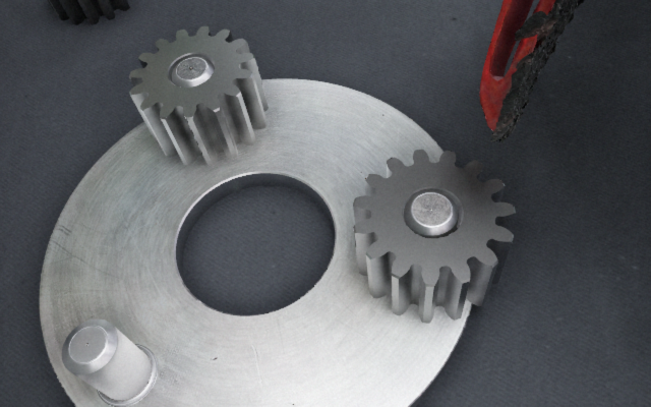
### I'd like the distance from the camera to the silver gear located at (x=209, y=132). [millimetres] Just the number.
196

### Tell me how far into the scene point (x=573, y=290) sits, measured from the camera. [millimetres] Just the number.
174

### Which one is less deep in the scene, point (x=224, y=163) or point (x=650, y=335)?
point (x=650, y=335)

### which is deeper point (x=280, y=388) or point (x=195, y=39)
point (x=195, y=39)

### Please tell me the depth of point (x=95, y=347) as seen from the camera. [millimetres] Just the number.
144

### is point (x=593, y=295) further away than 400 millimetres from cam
no

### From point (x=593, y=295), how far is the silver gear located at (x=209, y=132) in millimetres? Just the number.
129

